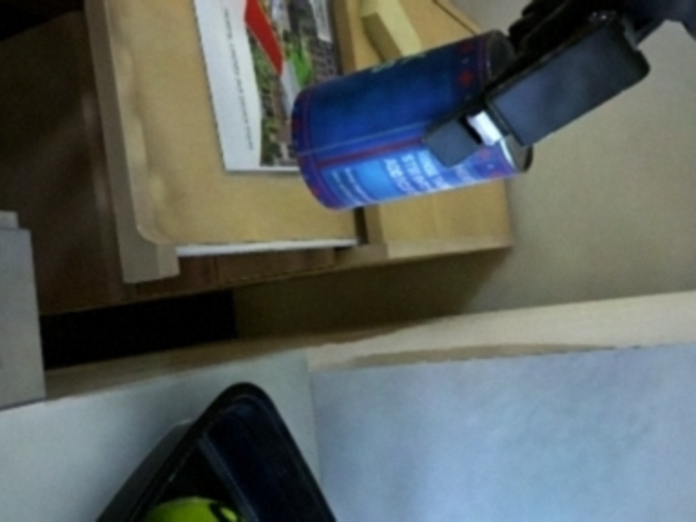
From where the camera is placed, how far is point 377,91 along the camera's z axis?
0.348 m

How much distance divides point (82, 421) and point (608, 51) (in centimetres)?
27.7

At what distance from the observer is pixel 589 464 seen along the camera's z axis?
1.347ft

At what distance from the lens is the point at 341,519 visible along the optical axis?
49.1 centimetres

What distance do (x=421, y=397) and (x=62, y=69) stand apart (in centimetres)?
73.0

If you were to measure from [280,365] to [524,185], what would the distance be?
0.847 metres

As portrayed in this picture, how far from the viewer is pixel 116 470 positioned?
1.110ft

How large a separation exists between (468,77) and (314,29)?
45.9 cm

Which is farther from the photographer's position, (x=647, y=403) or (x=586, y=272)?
(x=586, y=272)

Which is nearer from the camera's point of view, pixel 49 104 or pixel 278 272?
pixel 278 272

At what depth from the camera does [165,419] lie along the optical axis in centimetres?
37.1

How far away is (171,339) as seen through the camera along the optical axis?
1.480 m

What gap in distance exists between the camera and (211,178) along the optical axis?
1.846 feet

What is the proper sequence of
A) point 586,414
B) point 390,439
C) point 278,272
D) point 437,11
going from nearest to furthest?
1. point 586,414
2. point 390,439
3. point 278,272
4. point 437,11

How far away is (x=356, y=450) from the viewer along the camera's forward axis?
48.5 cm

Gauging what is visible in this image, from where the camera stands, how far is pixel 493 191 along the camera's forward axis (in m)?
1.162

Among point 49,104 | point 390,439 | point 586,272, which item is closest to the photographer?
point 390,439

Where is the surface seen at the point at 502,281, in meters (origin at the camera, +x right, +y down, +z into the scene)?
(0.279, 0.037, 1.229)

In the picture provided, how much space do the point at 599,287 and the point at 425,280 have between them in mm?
316

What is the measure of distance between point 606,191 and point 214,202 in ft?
2.623

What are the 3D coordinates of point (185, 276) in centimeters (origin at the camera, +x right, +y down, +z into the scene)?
(-19.9, 1.9, 85.6)

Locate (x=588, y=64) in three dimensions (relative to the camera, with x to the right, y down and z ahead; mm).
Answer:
(91, -75, 259)

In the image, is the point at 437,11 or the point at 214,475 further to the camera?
the point at 437,11
